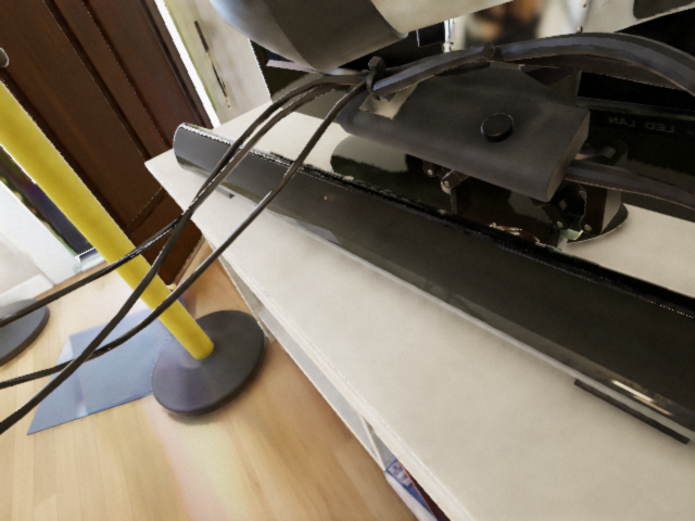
Operator: How far does the post at pixel (x=235, y=341) sit from the black soundbar at pixel (x=566, y=309) (centimetres)? Round it. Write numbers in words.
Robot: One hundred five centimetres
Operator: Which is nearest the camera out of the post at pixel (x=235, y=341) and the spot at (x=38, y=359)?
Robot: The post at pixel (x=235, y=341)
Operator: Tell me how much more distant the spot at (x=315, y=230) is than the spot at (x=404, y=26). In centimetres, please. Round it. Write numbers in words.
Robot: Thirty centimetres
Operator: What depth would a depth sensor at the camera report for the spot at (x=635, y=87) (centimetres)? Round it. Write numbers in words.
Robot: Twenty-eight centimetres
